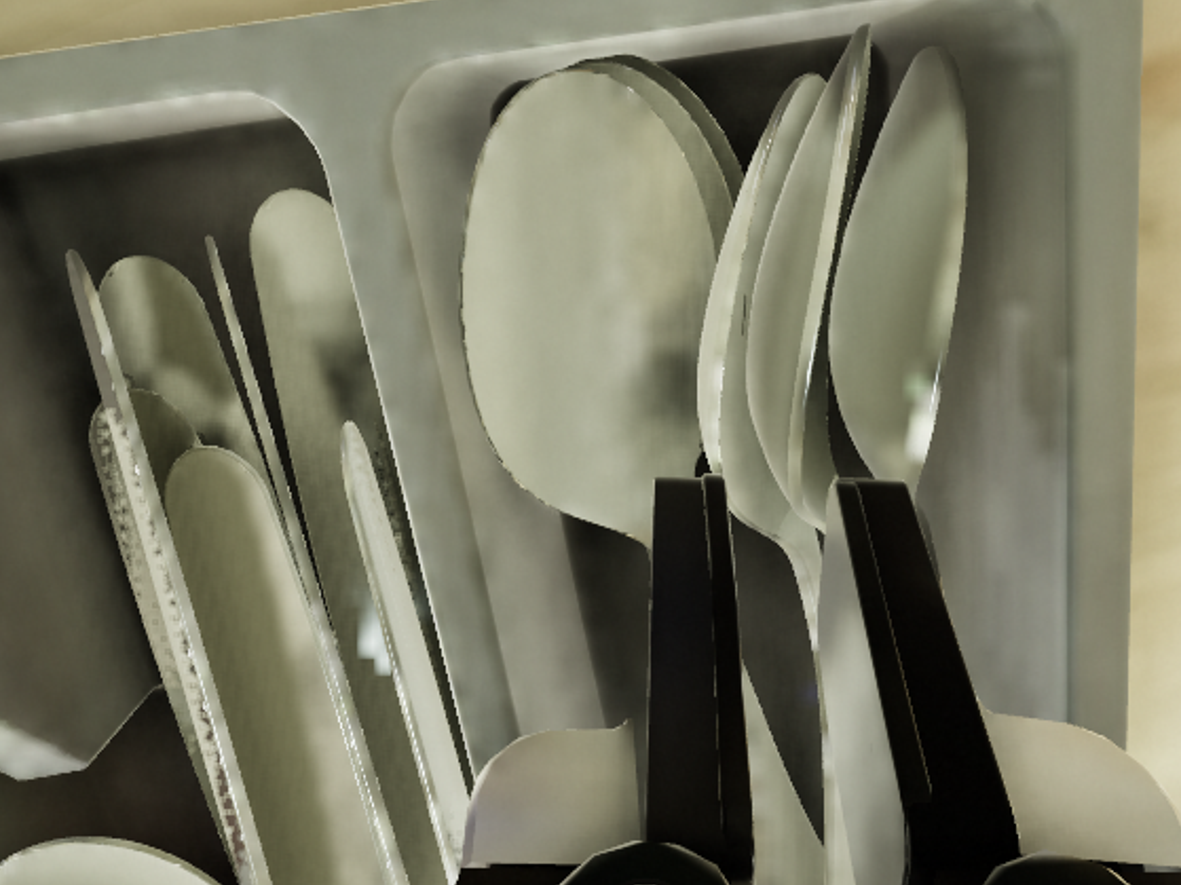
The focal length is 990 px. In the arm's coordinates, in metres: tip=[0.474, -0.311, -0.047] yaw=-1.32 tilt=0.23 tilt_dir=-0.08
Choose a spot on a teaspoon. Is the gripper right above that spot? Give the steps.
Teaspoon: pixel (812, 210)
Going straight down, the gripper lands at: (731, 442)
Offset right in the image ~ 0.004 m
Offset up in the image ~ 0.034 m
Image right, in the arm's axes = (cos(yaw), sin(yaw)) = (cos(-1.32), sin(-1.32)) = (0.248, -0.969)
Image up, in the arm's axes = (-sin(yaw), cos(yaw)) = (0.969, 0.248)
Move = offset right * image right + offset up * image up = 0.004 * (0.248, -0.969) + 0.034 * (0.969, 0.248) = (0.034, 0.005) m
Target = tip + move = (0.474, -0.311) + (0.034, 0.005) = (0.508, -0.306) m
Distance to move = sqrt(0.034**2 + 0.005**2) = 0.034 m
Lined up (within 0.02 m)? 0.034 >= 0.02, so no
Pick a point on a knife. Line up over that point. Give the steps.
Knife: pixel (360, 474)
Going straight down, the gripper lands at: (731, 442)
Offset right in the image ~ -0.047 m
Offset up in the image ~ -0.003 m
Image right, in the arm's axes = (cos(yaw), sin(yaw)) = (cos(-1.32), sin(-1.32)) = (0.248, -0.969)
Image up, in the arm's axes = (-sin(yaw), cos(yaw)) = (0.969, 0.248)
Move = offset right * image right + offset up * image up = -0.047 * (0.248, -0.969) + (-0.003) * (0.969, 0.248) = (-0.015, 0.045) m
Target = tip + move = (0.474, -0.311) + (-0.015, 0.045) = (0.459, -0.266) m
Distance to move = sqrt((-0.015)**2 + 0.045**2) = 0.047 m
Lined up already (within 0.02 m)? 0.047 >= 0.02, so no
